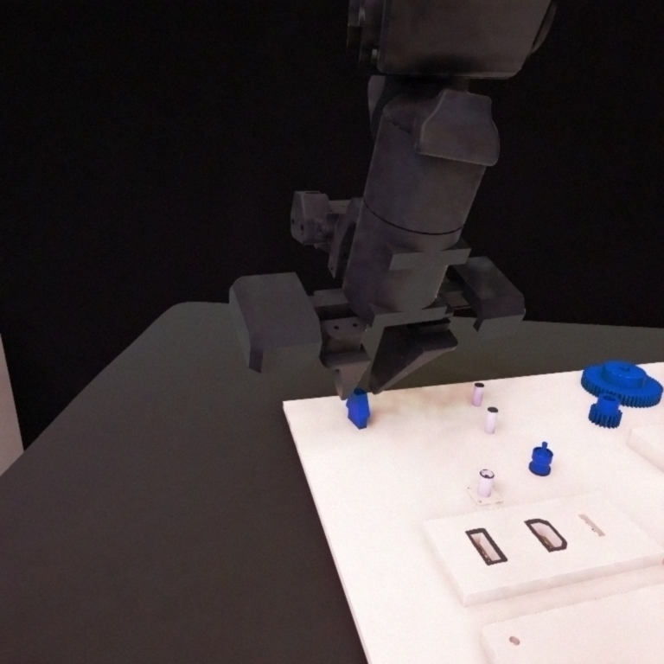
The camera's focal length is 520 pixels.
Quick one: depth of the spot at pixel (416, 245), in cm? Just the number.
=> 27
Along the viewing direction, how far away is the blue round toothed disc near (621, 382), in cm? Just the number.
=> 44
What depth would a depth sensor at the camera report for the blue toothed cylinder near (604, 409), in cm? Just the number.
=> 39
